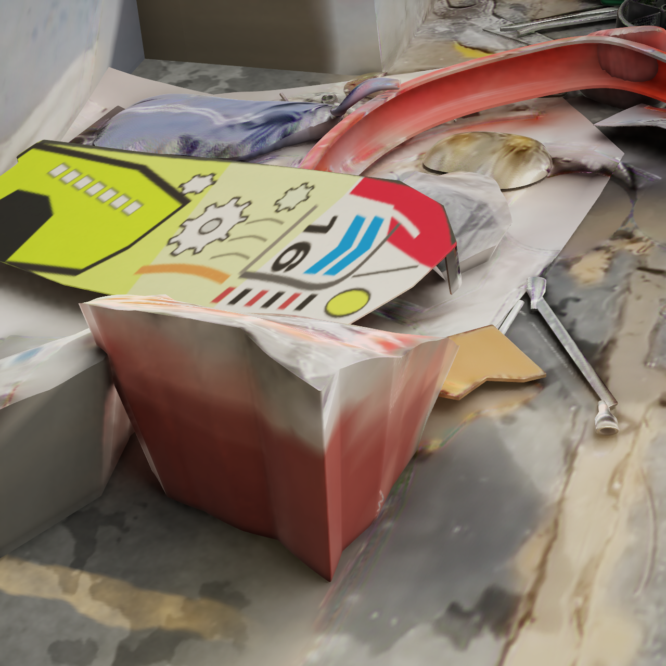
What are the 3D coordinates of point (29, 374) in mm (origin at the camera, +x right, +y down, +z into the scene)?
(-225, 31, 1268)

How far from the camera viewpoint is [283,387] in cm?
114.3

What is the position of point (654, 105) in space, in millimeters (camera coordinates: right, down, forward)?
(328, -232, 1749)

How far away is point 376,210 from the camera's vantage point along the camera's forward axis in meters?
1.497

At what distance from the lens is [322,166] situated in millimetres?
1658

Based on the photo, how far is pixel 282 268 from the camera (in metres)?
1.479

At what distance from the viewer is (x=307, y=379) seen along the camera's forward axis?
1.119m

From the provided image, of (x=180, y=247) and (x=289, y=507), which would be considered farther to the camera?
(x=180, y=247)

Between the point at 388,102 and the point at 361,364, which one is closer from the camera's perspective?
the point at 361,364

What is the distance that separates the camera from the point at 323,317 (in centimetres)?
143.3

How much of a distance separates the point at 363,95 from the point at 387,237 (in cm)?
25.1

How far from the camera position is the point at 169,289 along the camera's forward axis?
4.898ft

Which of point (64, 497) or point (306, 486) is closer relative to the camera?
point (306, 486)

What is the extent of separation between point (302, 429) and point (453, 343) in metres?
0.213

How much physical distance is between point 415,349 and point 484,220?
345 millimetres

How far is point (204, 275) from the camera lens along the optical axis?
149.5cm

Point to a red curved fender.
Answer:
(389, 117)

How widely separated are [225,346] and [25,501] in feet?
0.774
